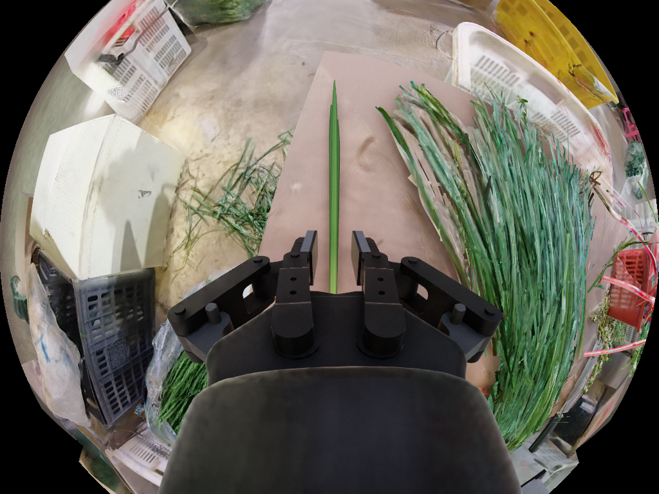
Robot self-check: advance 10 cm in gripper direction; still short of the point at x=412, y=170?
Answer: no
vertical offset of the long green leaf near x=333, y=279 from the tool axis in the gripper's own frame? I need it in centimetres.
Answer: 3.8 down
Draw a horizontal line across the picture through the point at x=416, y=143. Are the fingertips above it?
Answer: no
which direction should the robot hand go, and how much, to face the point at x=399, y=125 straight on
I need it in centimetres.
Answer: 5.9 right / 9.0 up
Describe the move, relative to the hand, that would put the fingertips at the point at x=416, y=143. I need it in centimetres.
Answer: 7.4 right / 7.5 up / 6.3 forward
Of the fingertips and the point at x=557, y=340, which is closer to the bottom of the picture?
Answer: the point at x=557, y=340
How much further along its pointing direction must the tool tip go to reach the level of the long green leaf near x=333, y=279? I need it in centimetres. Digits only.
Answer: 1.9
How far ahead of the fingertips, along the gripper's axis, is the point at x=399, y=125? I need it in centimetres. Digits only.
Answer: 6.6
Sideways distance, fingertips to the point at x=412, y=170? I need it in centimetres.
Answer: 6.9 right
